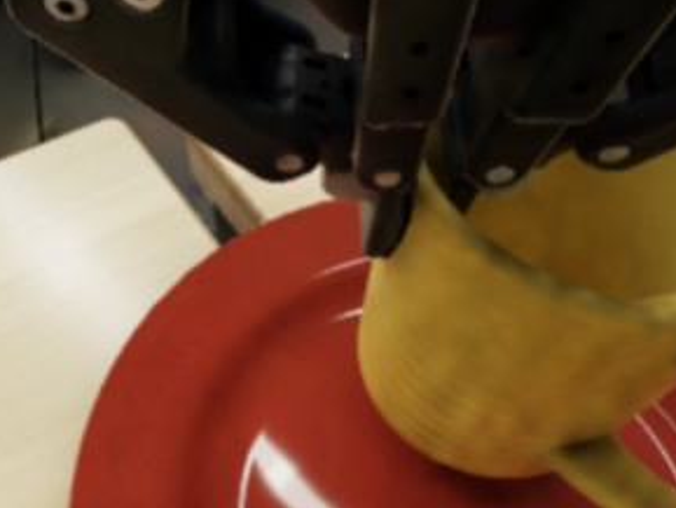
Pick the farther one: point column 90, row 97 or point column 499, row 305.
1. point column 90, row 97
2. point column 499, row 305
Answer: 1
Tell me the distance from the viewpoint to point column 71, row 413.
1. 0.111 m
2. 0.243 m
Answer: 2
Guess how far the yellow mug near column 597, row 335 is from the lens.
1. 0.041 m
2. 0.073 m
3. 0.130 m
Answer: 3
